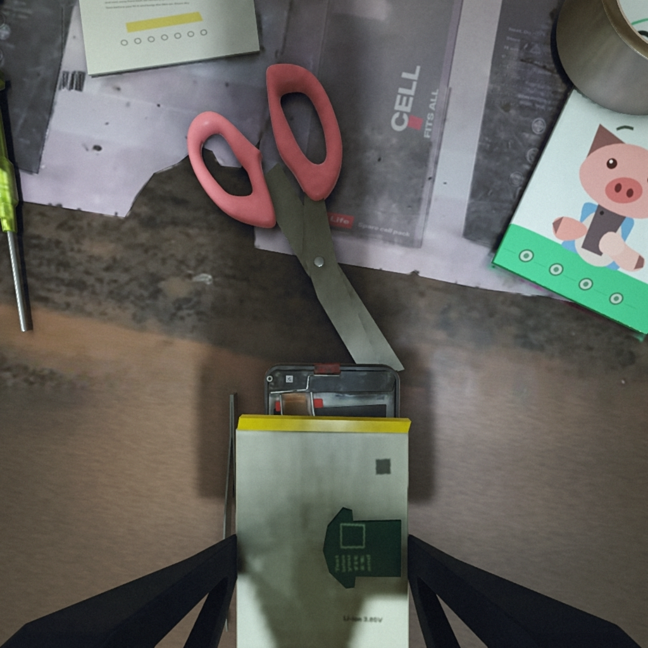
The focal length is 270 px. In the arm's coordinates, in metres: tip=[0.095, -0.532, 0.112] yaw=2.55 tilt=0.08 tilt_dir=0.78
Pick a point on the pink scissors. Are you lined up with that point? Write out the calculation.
Pink scissors: pixel (293, 223)
Where the gripper would land: (323, 498)
Error right in the picture ≈ -0.018 m
Error up in the picture ≈ 0.156 m
Picture right, in the arm's axes = (cos(yaw), sin(yaw)) = (cos(2.55), sin(2.55)) = (-0.830, 0.558)
Picture up, in the arm's axes = (-sin(yaw), cos(yaw)) = (-0.558, -0.830)
Move = error right × picture right + error up × picture up = -0.018 × (-0.830, 0.558) + 0.156 × (-0.558, -0.830) = (-0.072, -0.140) m
Goal = tip + move = (0.095, -0.532) + (-0.072, -0.140) = (0.023, -0.672) m
Distance to move = √((-0.072)² + (-0.140)²) = 0.157 m
Lined up (within 0.02 m)? 0.157 ≥ 0.02, so no
